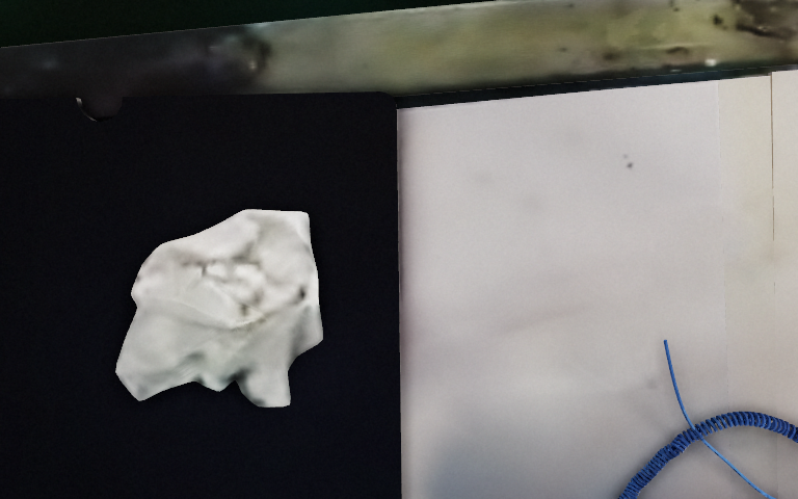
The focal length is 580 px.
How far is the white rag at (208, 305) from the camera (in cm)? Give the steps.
Actual size ≈ 12.0 cm
Opposite edges: (135, 302), (319, 311)
Apparent size = √((319 - 135)² + (311 - 302)²) = 184 px
Distance = focal length · actual size / apparent size = 580 · 12.0 / 184 = 37.8 cm
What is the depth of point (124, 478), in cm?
40.3
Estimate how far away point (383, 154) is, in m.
0.369
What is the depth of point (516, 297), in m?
0.381
